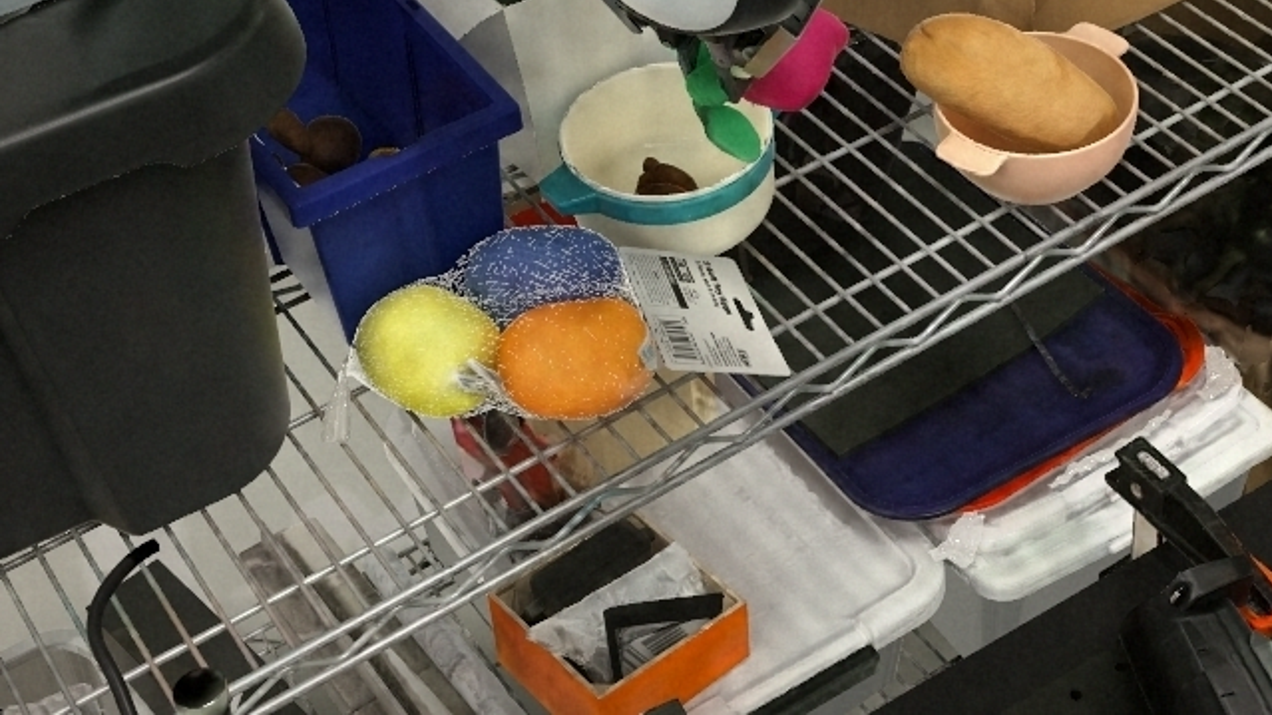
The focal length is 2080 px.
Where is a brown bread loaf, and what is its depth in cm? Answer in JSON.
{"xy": [938, 60], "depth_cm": 118.5}
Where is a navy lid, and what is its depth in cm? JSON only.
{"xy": [1022, 411], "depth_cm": 160.3}
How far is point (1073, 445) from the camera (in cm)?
157.0
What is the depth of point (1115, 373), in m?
1.63
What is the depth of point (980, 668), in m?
0.94
